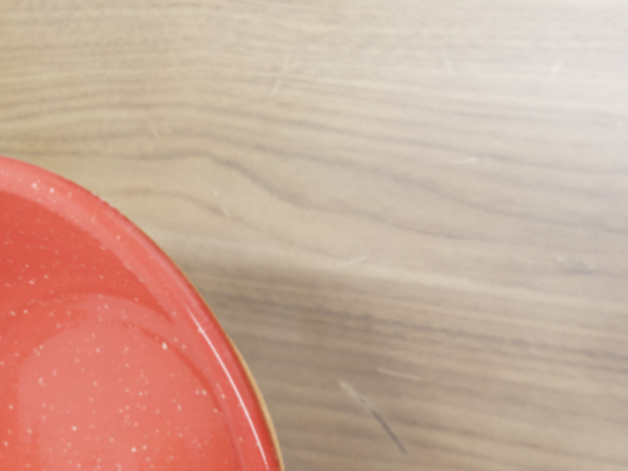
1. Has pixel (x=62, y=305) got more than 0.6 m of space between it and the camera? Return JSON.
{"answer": false}
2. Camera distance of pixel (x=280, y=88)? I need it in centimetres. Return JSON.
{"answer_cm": 43.3}
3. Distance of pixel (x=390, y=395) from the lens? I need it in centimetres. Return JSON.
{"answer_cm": 41.9}
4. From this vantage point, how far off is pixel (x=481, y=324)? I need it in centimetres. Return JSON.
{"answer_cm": 40.0}
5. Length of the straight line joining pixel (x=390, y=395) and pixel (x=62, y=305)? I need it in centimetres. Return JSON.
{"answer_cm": 17.3}
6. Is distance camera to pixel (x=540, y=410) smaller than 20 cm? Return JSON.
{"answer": false}
